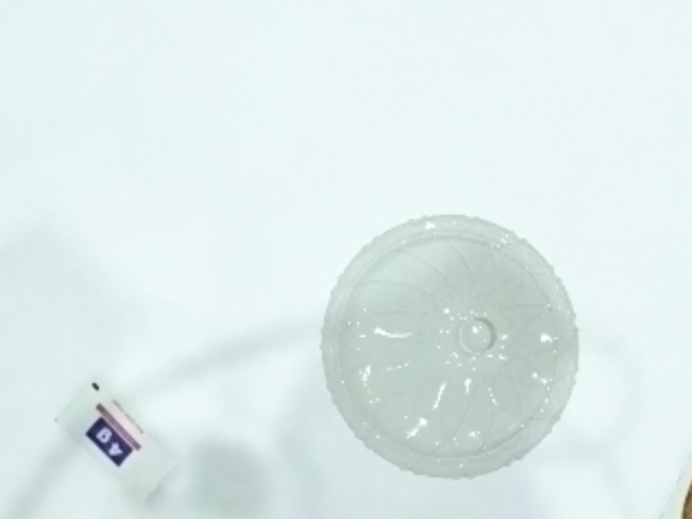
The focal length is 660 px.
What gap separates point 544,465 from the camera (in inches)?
11.62

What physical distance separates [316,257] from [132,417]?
0.115m

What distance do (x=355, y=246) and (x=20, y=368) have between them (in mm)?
175

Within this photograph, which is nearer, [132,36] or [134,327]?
[134,327]

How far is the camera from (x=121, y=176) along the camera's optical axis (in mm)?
314

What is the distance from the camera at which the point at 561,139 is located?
33.2cm

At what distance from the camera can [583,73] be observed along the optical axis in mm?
341

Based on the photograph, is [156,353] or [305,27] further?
[305,27]

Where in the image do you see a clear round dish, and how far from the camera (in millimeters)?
(423, 318), 272 millimeters

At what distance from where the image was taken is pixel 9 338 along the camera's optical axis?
29.3 centimetres

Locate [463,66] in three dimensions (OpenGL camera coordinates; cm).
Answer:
(6.3, 10.3, -33.7)

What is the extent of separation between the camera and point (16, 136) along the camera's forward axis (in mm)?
316

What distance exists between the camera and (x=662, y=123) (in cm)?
33.8

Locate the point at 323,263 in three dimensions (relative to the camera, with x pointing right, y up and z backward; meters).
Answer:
(-0.011, -0.002, -0.310)

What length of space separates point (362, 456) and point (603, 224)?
0.169 meters

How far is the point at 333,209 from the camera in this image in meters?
0.316

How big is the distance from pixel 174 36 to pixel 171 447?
21.3 cm
